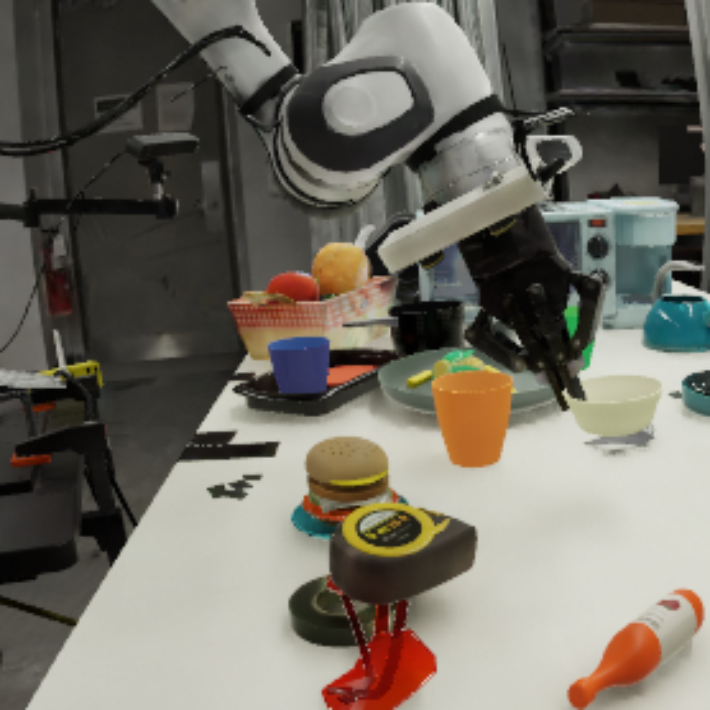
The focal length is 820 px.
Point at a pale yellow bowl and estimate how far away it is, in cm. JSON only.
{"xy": [626, 394], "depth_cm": 66.8}
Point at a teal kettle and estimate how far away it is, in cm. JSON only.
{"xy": [701, 325], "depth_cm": 111.5}
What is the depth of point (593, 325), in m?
0.626
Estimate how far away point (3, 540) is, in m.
0.647
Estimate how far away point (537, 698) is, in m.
0.421
